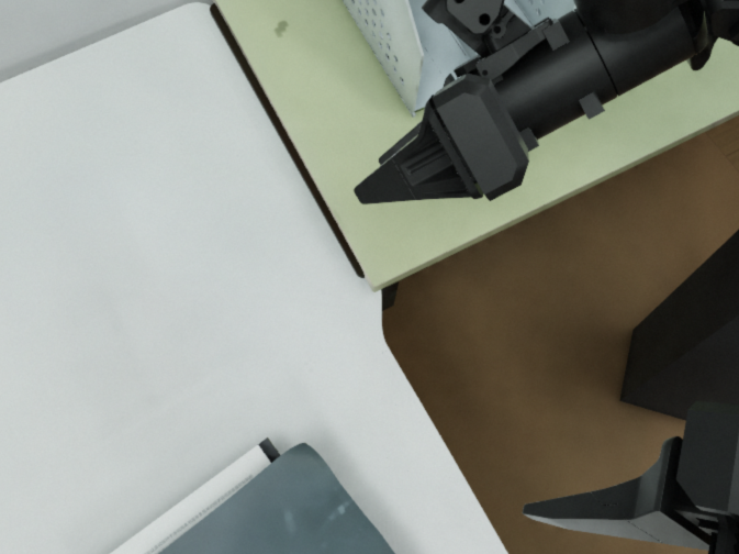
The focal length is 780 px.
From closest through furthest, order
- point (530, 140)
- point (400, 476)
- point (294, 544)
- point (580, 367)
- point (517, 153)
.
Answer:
point (517, 153), point (530, 140), point (294, 544), point (400, 476), point (580, 367)

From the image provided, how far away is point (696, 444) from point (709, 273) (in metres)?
0.916

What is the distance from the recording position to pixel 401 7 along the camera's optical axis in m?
0.684

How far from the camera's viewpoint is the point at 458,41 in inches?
31.65

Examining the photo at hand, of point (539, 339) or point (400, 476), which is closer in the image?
point (400, 476)

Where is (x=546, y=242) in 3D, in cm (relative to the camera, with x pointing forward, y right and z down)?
(151.6, 34.4, -6.7)

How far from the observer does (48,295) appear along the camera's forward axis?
28.25 inches

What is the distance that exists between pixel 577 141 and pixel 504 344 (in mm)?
720

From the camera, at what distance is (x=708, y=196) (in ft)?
5.108

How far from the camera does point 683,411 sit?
4.425ft

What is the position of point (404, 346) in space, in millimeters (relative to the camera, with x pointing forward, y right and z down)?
(1436, 65, 129)

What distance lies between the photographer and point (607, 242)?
1.518 metres

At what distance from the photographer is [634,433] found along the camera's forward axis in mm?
1382

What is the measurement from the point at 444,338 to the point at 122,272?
0.815 m

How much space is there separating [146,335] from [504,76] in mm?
416

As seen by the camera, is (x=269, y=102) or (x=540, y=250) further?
(x=540, y=250)

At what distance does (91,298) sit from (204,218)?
5.06 inches

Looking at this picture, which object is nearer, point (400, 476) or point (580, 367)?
point (400, 476)

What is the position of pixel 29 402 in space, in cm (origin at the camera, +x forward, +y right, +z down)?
(68.0, -29.9, 11.1)

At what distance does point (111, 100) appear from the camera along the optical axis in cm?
79.7

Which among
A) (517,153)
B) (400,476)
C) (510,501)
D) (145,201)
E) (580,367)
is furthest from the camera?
(580,367)

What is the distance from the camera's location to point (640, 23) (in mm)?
397

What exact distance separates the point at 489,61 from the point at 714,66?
475 millimetres
